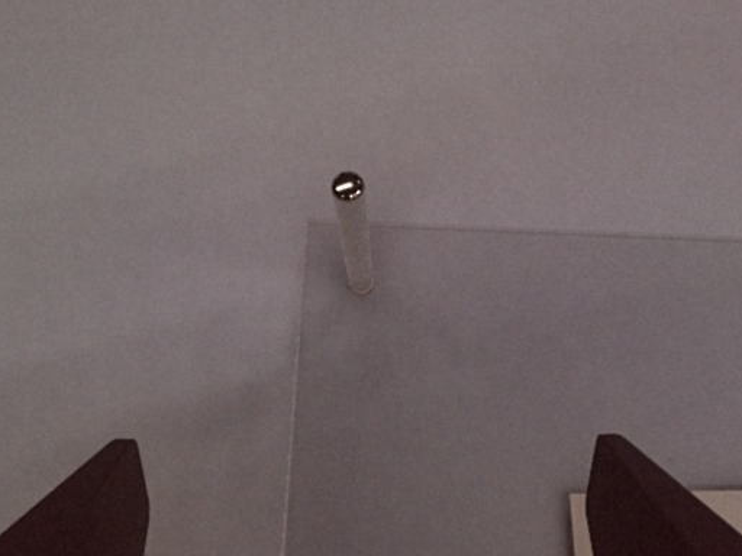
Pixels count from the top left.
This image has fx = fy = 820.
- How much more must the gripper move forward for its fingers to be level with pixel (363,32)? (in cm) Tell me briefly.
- Looks like 15.2 cm.
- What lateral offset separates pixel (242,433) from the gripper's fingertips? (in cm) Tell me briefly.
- Around 3.1 cm to the left.
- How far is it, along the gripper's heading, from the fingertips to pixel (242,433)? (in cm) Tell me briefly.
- Roughly 7.1 cm.
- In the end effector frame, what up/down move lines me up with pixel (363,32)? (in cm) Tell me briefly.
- 1.5 cm up in the tool frame.
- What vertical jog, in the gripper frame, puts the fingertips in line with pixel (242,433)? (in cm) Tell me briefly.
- Move 6.1 cm down.
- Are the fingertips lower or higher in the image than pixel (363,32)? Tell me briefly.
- In the image, the fingertips appear lower than pixel (363,32).
